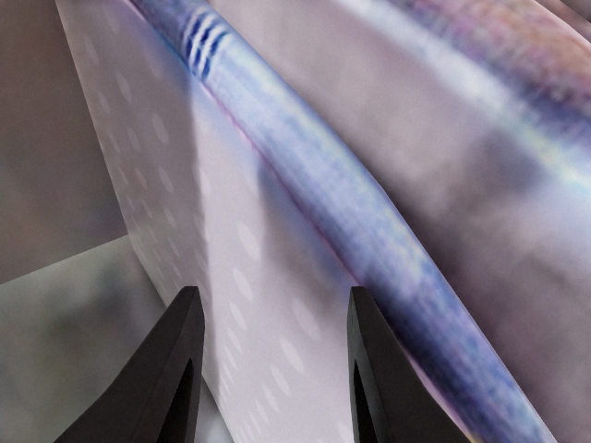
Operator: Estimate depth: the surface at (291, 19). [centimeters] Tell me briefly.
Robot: The surface at (291, 19) sits about 11.2 cm away.
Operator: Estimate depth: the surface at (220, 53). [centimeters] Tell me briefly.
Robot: The surface at (220, 53) sits about 13.2 cm away.
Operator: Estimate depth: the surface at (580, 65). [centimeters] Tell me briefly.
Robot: The surface at (580, 65) sits about 7.7 cm away.
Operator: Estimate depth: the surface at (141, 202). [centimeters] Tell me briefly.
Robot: The surface at (141, 202) sits about 30.3 cm away.
